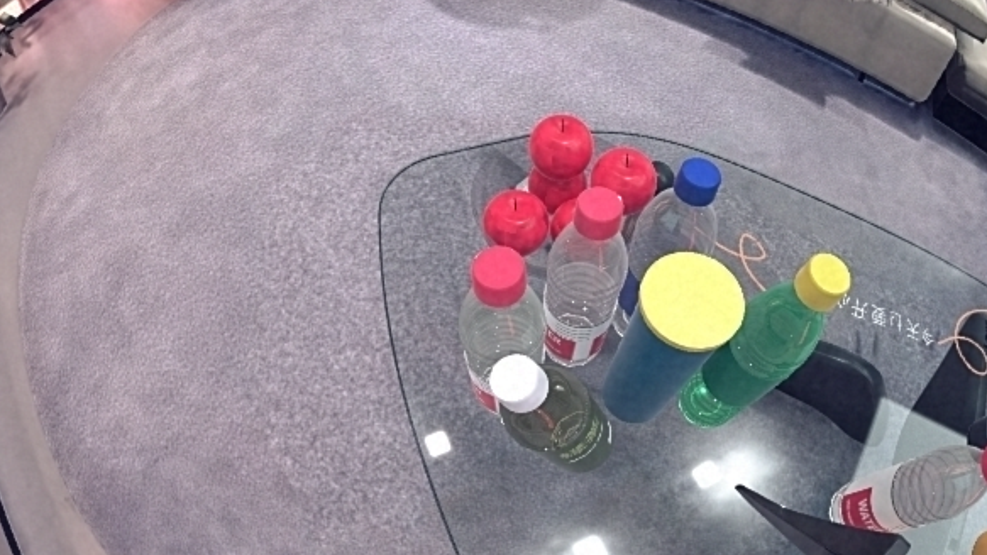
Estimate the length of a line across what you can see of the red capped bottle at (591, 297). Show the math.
True size ≈ 5.8 cm
Opposite edges: (545, 289), (617, 303)
Size in pixels = √((617 - 545)² + (303 - 289)²) = 73 px
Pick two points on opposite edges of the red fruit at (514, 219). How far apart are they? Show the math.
True size ≈ 6.5 cm
Opposite edges: (487, 205), (546, 235)
Size in pixels = √((546 - 487)² + (235 - 205)²) = 66 px
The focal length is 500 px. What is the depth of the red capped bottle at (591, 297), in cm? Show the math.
Distance = focal length · true size / size in pixels = 500 · 5.8 / 73 = 39.7 cm
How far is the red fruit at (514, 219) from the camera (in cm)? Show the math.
Distance = focal length · true size / size in pixels = 500 · 6.5 / 66 = 49.2 cm
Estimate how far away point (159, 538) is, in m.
0.554
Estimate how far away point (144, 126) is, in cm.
118.3
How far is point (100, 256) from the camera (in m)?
0.892
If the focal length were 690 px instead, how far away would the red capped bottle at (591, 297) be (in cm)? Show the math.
Distance = focal length · true size / size in pixels = 690 · 5.8 / 73 = 54.8 cm
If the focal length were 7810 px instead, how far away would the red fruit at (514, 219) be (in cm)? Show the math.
Distance = focal length · true size / size in pixels = 7810 · 6.5 / 66 = 769.2 cm
